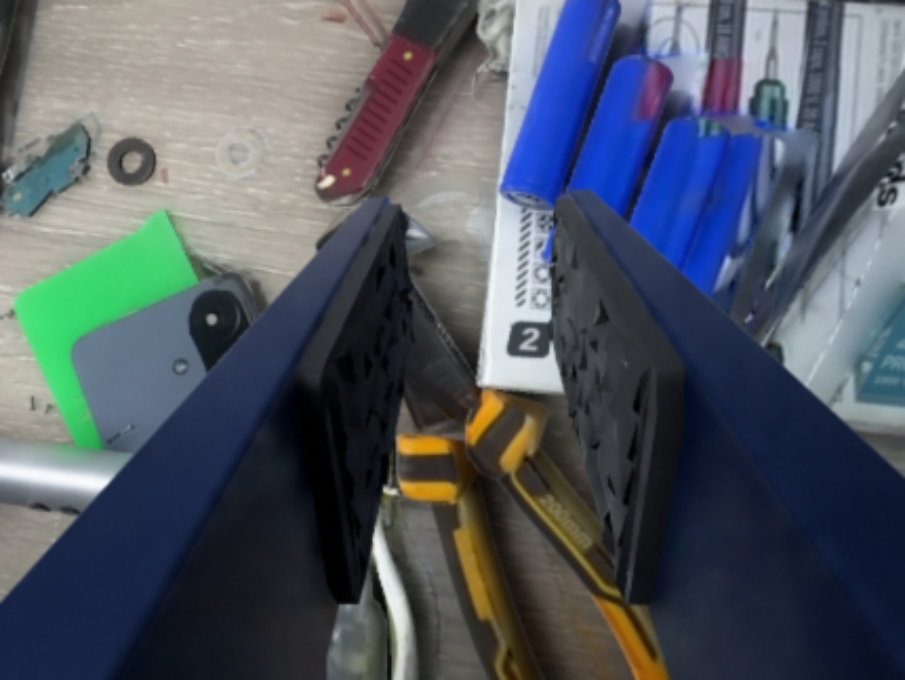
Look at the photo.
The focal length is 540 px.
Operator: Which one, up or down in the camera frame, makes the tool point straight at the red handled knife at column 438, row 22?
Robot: Up
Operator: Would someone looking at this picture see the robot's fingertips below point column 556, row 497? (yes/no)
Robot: No
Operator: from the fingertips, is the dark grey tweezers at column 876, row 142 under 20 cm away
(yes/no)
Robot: Yes
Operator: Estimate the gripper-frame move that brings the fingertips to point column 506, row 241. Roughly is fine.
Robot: 1 cm to the right, then 2 cm down, then 8 cm forward
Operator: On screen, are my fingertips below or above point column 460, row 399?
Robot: Above
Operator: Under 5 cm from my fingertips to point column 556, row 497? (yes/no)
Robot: No
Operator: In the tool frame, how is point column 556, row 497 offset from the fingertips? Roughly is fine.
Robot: 3 cm to the right, then 9 cm down, then 5 cm forward
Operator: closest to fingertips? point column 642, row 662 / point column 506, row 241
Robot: Point column 506, row 241
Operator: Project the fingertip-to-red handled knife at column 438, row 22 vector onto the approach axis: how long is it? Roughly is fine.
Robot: Around 13 cm
